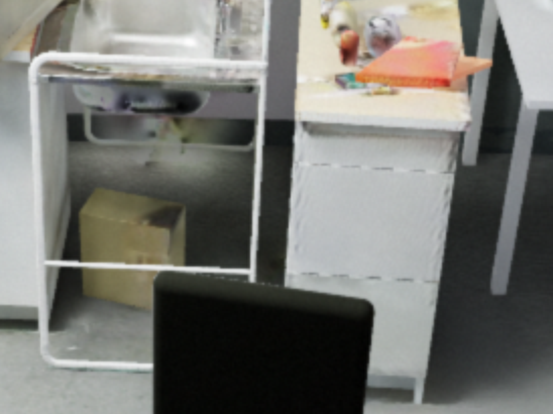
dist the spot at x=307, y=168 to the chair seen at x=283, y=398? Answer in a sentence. Going straight from the spot at x=307, y=168 to the chair seen at x=283, y=398 covers 2.6 ft.
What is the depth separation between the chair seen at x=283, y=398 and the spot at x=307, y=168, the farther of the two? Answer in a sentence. The spot at x=307, y=168 sits deeper in the scene than the chair seen at x=283, y=398, by 2.1 ft.
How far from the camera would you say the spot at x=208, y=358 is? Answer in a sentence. Measured from the camera, the spot at x=208, y=358 is 9.6 ft away.
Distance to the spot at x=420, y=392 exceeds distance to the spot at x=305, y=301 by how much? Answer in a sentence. The difference in camera distance, the spot at x=420, y=392 minus the spot at x=305, y=301, is 3.9 ft.
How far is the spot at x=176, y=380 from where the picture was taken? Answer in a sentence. From the lens, the spot at x=176, y=380 is about 9.8 ft away.
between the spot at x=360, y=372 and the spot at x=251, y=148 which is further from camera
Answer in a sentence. Of the spot at x=360, y=372 and the spot at x=251, y=148, the more remote from the camera is the spot at x=251, y=148.
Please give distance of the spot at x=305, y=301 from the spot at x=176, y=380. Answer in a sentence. The Euclidean distance from the spot at x=305, y=301 to the spot at x=176, y=380 measures 1.1 ft.
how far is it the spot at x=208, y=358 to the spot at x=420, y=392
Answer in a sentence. The vector from the spot at x=208, y=358 to the spot at x=420, y=392 has a length of 3.9 ft.
